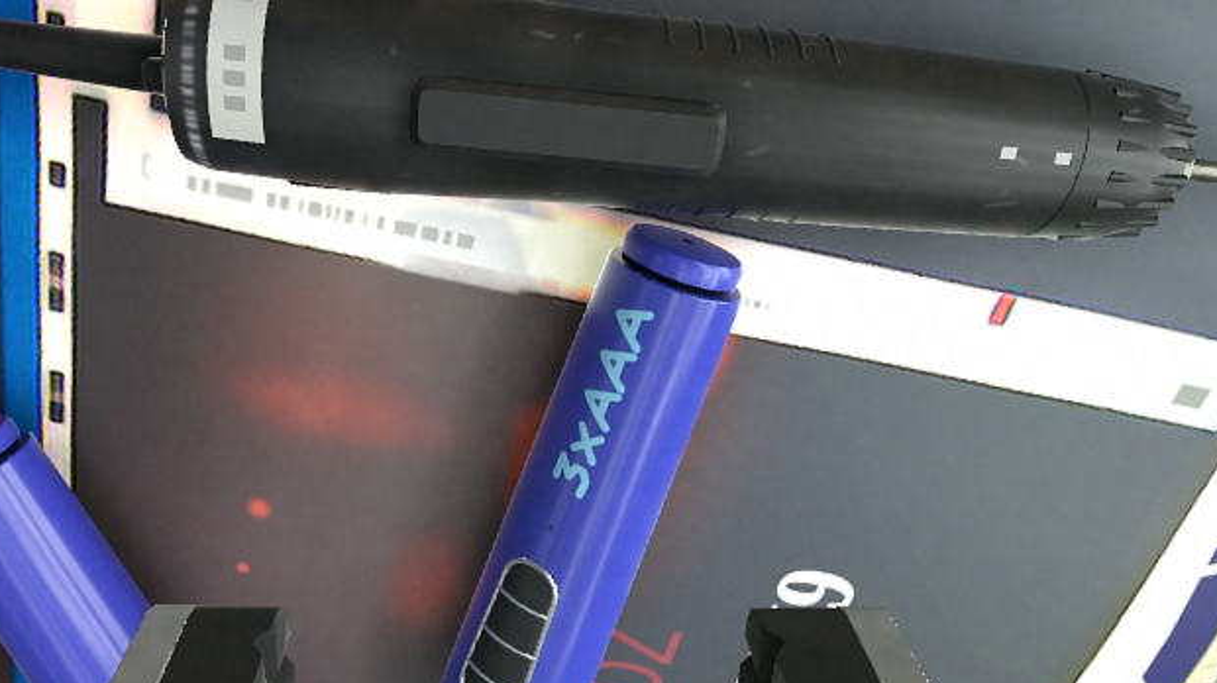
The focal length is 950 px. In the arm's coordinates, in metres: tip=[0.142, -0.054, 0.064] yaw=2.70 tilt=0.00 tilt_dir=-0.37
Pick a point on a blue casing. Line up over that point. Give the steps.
Blue casing: pixel (642, 291)
Going straight down, the gripper lands at: (509, 267)
Error right in the picture ~ 0.028 m
Error up in the picture ~ 0.006 m, after correcting for the viewing angle (in raw pixels, the point is below the landing spot)
Picture right, in the arm's axes = (cos(yaw), sin(yaw)) = (cos(2.70), sin(2.70)) = (-0.904, 0.427)
Picture up, in the arm's axes = (-sin(yaw), cos(yaw)) = (-0.427, -0.904)
Move = error right * picture right + error up * picture up = 0.028 * (-0.904, 0.427) + 0.006 * (-0.427, -0.904) = (-0.028, 0.007) m
New position = tip + move = (0.142, -0.054) + (-0.028, 0.007) = (0.114, -0.047) m
Length of the move = sqrt((-0.028)**2 + 0.007**2) = 0.029 m
Lined up already (within 0.02 m)? 0.029 >= 0.02, so no
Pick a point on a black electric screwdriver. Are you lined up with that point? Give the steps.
Black electric screwdriver: pixel (462, 120)
Going straight down, the gripper lands at: (509, 267)
Error right in the picture ~ -0.009 m
Error up in the picture ~ 0.043 m
Picture right, in the arm's axes = (cos(yaw), sin(yaw)) = (cos(2.70), sin(2.70)) = (-0.904, 0.427)
Picture up, in the arm's axes = (-sin(yaw), cos(yaw)) = (-0.427, -0.904)
Move = error right * picture right + error up * picture up = -0.009 * (-0.904, 0.427) + 0.043 * (-0.427, -0.904) = (-0.010, -0.043) m
New position = tip + move = (0.142, -0.054) + (-0.010, -0.043) = (0.132, -0.097) m
Length of the move = sqrt((-0.010)**2 + (-0.043)**2) = 0.044 m
Lined up (within 0.02 m)? 0.044 >= 0.02, so no
